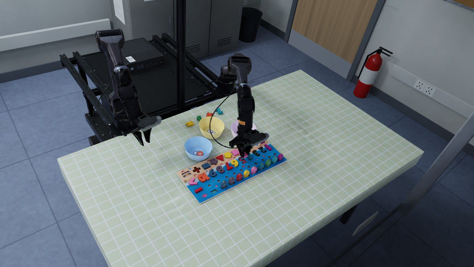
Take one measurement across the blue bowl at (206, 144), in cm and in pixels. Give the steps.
True span ≈ 11.6 cm
Edge pixels: (184, 148), (212, 148)
Span in the image = 212 - 184 = 28 px
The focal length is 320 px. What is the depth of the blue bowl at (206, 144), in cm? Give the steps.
Depth = focal length * true span / span in the image = 320 * 11.6 / 28 = 132.6 cm
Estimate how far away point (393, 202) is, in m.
2.300
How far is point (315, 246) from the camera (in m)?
1.975
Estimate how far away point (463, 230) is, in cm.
219.2
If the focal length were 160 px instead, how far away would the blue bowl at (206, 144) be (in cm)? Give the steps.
Depth = focal length * true span / span in the image = 160 * 11.6 / 28 = 66.3 cm
